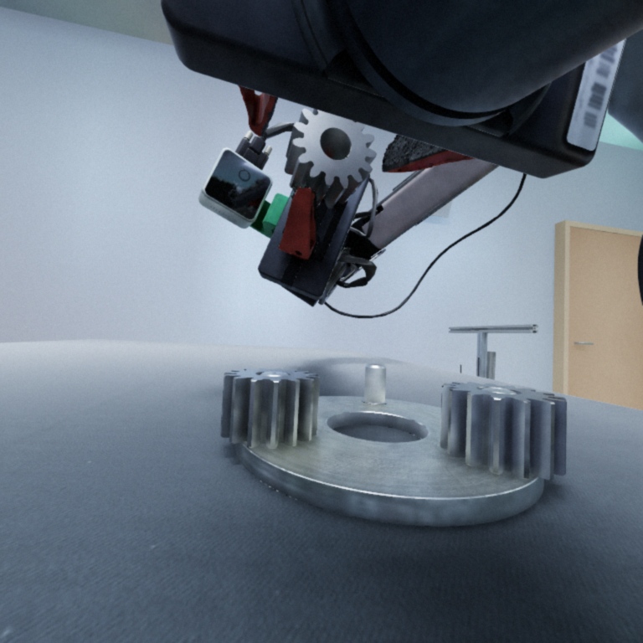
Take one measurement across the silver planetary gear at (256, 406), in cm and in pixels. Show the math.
Physical span ≈ 4.0 cm
Edge pixels: (221, 405), (318, 410)
Span in the image = √((318 - 221)² + (410 - 405)²) = 97 px
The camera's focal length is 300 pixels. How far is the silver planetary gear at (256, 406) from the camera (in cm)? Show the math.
Distance from the camera = focal length × physical span / span in the image = 300 × 4.0 / 97 = 12.4 cm
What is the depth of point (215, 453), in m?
0.125
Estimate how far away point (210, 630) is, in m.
0.051
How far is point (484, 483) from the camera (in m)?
0.093
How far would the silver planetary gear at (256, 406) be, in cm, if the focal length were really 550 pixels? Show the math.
Distance from the camera = focal length × physical span / span in the image = 550 × 4.0 / 97 = 22.7 cm
